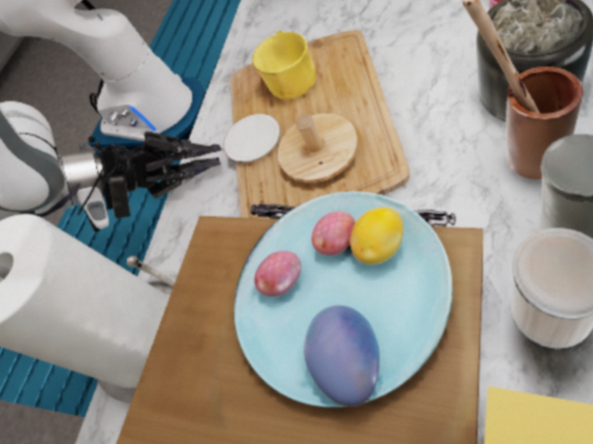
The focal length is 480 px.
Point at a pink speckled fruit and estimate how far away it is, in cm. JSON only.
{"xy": [277, 269], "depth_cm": 56.1}
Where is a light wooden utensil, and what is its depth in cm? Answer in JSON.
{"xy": [471, 5], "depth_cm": 52.9}
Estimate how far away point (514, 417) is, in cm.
32.0
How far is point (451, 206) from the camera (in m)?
0.742
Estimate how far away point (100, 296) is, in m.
0.572
